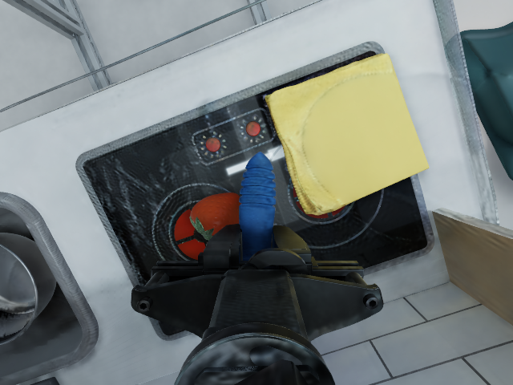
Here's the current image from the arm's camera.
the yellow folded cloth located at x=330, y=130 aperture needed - 106 mm
